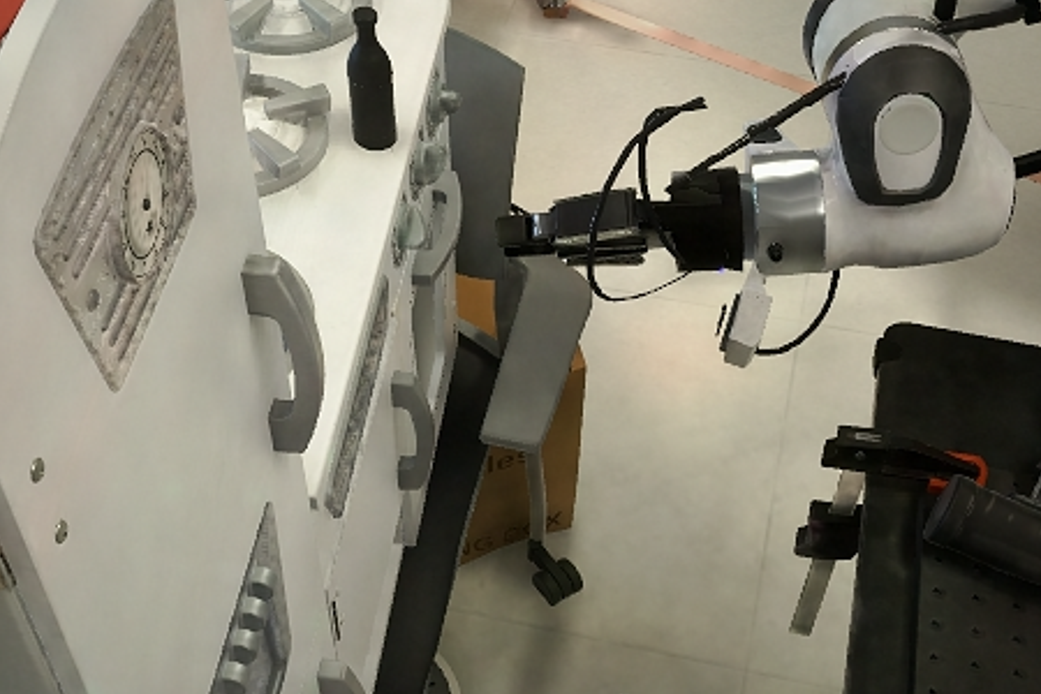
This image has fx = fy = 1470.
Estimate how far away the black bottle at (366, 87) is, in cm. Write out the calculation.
True span ≈ 3.0 cm
Opposite edges: (349, 89), (393, 86)
Apparent span = √((393 − 349)² + (89 − 86)²) = 44 px
Depth = focal length × true span / apparent span = 1470 × 3.0 / 44 = 100.2 cm
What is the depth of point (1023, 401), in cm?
108.4
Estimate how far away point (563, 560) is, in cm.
184.2
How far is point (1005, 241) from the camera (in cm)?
229.1
